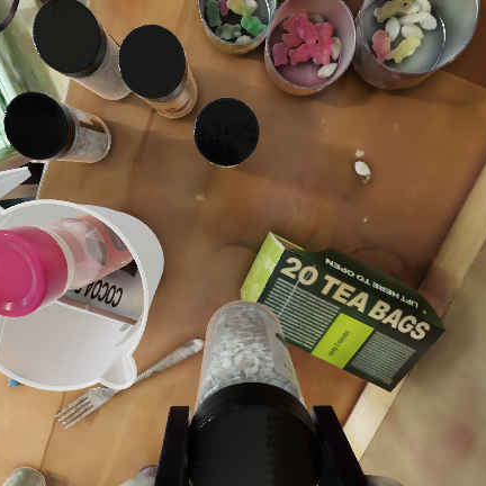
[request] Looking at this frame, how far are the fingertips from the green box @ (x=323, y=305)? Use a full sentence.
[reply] The Euclidean distance from the gripper fingertips to the green box @ (x=323, y=305) is 0.146 m.
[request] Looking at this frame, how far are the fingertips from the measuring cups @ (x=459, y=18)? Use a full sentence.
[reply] The Euclidean distance from the gripper fingertips to the measuring cups @ (x=459, y=18) is 0.332 m.
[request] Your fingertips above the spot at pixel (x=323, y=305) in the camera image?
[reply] No.
